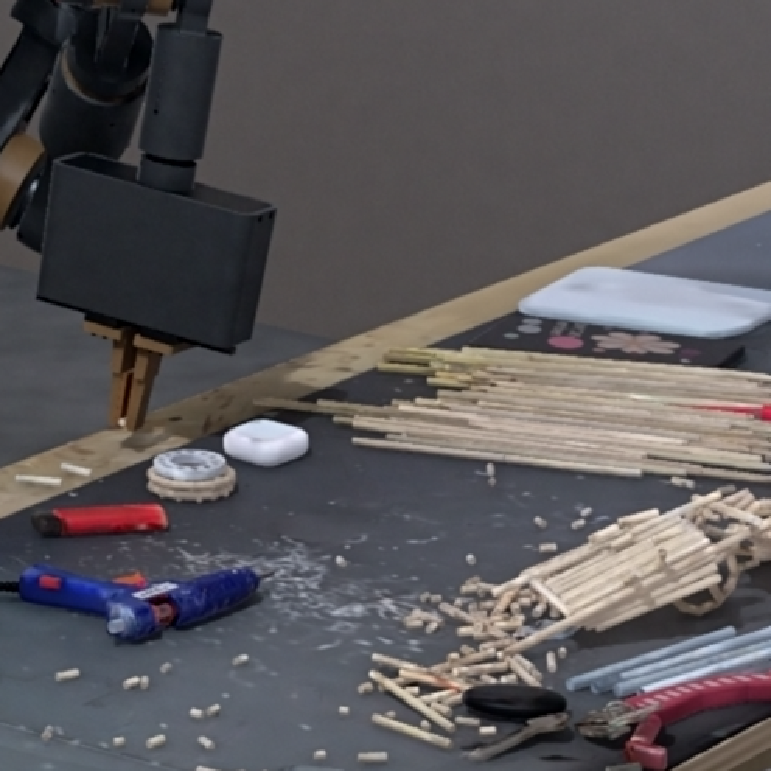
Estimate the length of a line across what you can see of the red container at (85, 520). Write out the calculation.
Real span ≈ 8.2 cm
Opposite edges: (31, 523), (166, 516)
Span in the image = √((166 − 31)² + (523 − 516)²) = 135 px
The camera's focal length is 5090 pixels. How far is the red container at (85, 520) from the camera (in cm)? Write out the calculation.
Depth = focal length × real span / span in the image = 5090 × 8.2 / 135 = 309.2 cm
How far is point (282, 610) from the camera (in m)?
2.950
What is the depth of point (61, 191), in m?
3.199
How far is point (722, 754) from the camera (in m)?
2.746
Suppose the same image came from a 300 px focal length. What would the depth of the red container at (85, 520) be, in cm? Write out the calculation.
Depth = focal length × real span / span in the image = 300 × 8.2 / 135 = 18.2 cm
